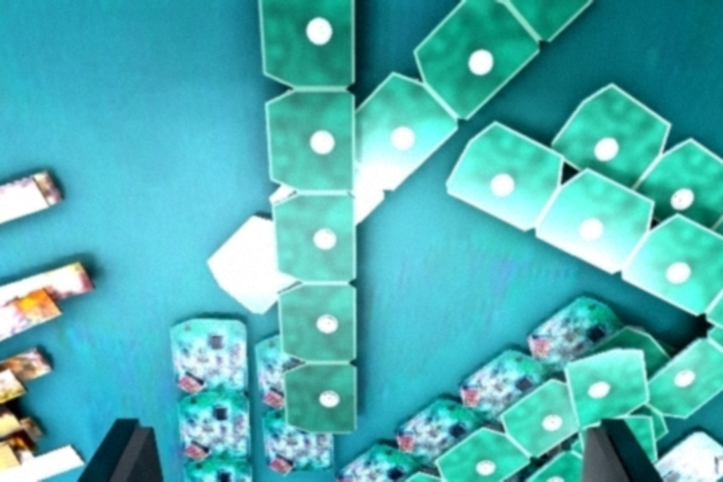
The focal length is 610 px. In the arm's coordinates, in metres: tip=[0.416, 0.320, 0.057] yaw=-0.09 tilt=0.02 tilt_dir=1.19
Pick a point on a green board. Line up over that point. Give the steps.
Green board: at (615, 237)
Spot straight below the gripper: (367, 266)
Offset right in the picture ≈ 0.071 m
Offset up in the picture ≈ 0.013 m
Picture right, in the arm's axes = (cos(yaw), sin(yaw)) = (cos(-0.09), sin(-0.09)) = (0.996, -0.090)
Picture up, in the arm's axes = (-sin(yaw), cos(yaw)) = (0.090, 0.996)
Move = offset right * picture right + offset up * picture up = 0.071 * (0.996, -0.090) + 0.013 * (0.090, 0.996) = (0.072, 0.007) m
Goal = tip + move = (0.416, 0.320) + (0.072, 0.007) = (0.488, 0.327) m
Length of the move = sqrt(0.072^2 + 0.007^2) = 0.072 m
Lined up already (within 0.02 m)? 0.072 >= 0.02, so no
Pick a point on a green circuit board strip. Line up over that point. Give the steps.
Green circuit board strip: at (308, 159)
Spot straight below the gripper: (367, 266)
Offset right in the picture ≈ -0.016 m
Offset up in the picture ≈ 0.036 m
Picture right, in the arm's axes = (cos(yaw), sin(yaw)) = (cos(-0.09), sin(-0.09)) = (0.996, -0.090)
Picture up, in the arm's axes = (-sin(yaw), cos(yaw)) = (0.090, 0.996)
Move = offset right * picture right + offset up * picture up = -0.016 * (0.996, -0.090) + 0.036 * (0.090, 0.996) = (-0.013, 0.037) m
Goal = tip + move = (0.416, 0.320) + (-0.013, 0.037) = (0.403, 0.357) m
Length of the move = sqrt((-0.013)^2 + 0.037^2) = 0.039 m
Lined up already (within 0.02 m)? 0.039 >= 0.02, so no
